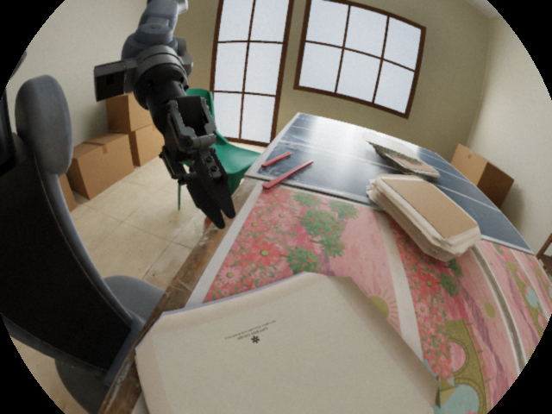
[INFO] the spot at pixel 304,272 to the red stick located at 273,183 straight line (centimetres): 20
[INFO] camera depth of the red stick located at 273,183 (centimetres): 37
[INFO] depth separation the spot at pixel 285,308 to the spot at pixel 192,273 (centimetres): 3
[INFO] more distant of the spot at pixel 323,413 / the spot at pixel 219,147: spot at pixel 219,147
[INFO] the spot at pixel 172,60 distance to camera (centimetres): 18
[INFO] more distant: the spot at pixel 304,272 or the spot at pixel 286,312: spot at pixel 304,272
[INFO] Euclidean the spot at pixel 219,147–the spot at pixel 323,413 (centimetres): 137
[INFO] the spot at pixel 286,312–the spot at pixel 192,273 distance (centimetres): 11
